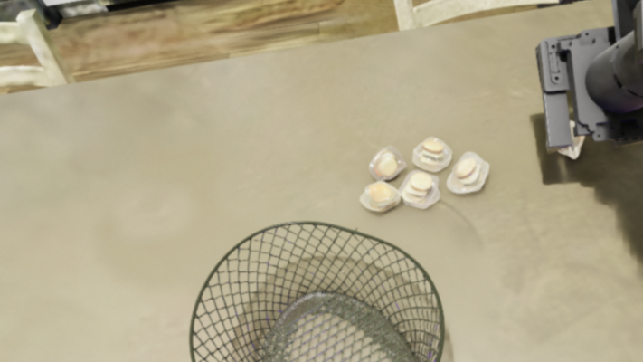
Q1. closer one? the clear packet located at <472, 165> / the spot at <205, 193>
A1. the clear packet located at <472, 165>

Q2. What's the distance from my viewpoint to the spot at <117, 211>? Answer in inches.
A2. 23.9 in

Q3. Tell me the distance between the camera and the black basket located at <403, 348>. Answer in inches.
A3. 17.2 in

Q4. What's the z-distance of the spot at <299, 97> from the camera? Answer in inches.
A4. 26.9 in

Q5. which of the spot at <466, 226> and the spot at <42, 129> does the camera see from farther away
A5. the spot at <42, 129>

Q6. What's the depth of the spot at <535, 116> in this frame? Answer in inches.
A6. 23.0 in

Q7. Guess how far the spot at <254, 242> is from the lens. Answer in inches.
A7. 21.3 in

